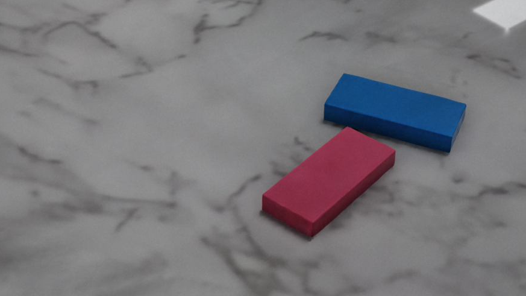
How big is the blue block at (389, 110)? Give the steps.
Real size ≈ 4.4 cm
Opposite edges: (329, 95), (459, 128)
Size in pixels = √((459 - 329)² + (128 - 95)²) = 134 px
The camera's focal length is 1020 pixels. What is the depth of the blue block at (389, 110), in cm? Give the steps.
Depth = focal length · real size / size in pixels = 1020 · 4.4 / 134 = 33.5 cm
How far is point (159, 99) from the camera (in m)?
0.344
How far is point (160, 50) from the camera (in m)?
0.369
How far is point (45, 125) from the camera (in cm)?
33.1
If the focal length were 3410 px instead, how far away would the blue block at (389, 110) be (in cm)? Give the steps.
Depth = focal length · real size / size in pixels = 3410 · 4.4 / 134 = 112.0 cm
